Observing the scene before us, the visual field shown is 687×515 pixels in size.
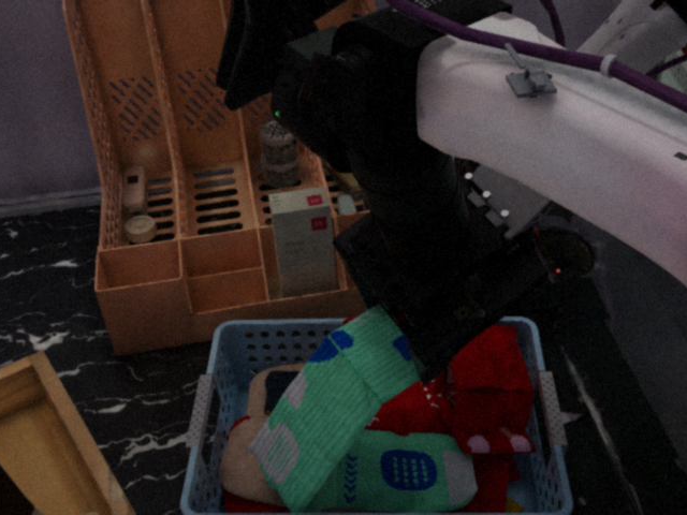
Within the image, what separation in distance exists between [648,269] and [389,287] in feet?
1.636

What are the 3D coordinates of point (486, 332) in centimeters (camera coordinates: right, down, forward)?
(12.4, 6.5, 76.8)

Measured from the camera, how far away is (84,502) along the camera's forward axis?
759mm

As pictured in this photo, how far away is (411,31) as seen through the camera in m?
0.420

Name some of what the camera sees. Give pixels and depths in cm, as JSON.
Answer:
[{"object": "mint green socks", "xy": [309, 423], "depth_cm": 66.2}]

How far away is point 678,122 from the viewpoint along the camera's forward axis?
34.9cm

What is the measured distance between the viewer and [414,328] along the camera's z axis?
0.567 m

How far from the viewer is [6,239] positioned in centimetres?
106.3

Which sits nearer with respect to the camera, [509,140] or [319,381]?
[509,140]

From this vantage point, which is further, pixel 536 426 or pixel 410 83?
pixel 536 426

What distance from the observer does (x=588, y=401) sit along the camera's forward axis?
82.6 centimetres

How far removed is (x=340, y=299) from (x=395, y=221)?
15.57 inches

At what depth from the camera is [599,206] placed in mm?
371

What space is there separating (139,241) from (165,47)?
0.232m

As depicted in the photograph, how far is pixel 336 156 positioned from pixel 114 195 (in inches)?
22.61

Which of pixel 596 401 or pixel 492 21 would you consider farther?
pixel 596 401

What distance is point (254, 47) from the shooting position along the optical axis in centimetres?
73.5

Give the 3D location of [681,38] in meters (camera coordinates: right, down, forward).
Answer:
(0.311, -0.202, 0.815)
